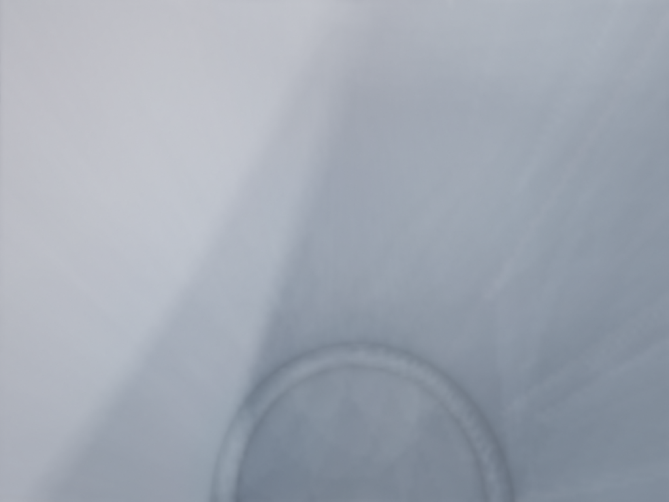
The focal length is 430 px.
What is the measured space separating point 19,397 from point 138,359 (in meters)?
0.019

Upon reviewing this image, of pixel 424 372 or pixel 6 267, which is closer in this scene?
pixel 6 267

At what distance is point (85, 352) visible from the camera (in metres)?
0.050

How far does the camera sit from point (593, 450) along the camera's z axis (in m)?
0.064

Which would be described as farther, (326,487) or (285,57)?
(326,487)

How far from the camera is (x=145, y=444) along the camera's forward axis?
63 millimetres

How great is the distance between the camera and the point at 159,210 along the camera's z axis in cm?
5.4

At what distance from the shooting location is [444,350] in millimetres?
95

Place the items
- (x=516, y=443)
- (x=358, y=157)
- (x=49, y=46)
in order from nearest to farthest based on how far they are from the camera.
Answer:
(x=49, y=46) → (x=358, y=157) → (x=516, y=443)

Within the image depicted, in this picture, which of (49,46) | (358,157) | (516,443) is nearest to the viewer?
(49,46)

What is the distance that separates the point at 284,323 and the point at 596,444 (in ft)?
0.190

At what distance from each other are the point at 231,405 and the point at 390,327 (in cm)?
3.9

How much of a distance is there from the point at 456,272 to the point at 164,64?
0.056 meters

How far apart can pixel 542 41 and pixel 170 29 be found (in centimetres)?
3.9

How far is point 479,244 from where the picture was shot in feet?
0.229

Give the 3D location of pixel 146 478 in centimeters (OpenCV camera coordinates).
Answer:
(-2.8, 3.3, 6.3)

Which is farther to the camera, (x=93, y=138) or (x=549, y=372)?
(x=549, y=372)

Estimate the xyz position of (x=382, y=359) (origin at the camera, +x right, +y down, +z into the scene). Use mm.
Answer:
(12, 27, 106)

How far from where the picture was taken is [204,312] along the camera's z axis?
2.78 inches

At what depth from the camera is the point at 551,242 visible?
0.060 m

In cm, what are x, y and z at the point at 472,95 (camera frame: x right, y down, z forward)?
(1.7, -1.9, 5.3)

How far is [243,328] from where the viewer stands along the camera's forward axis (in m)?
0.082
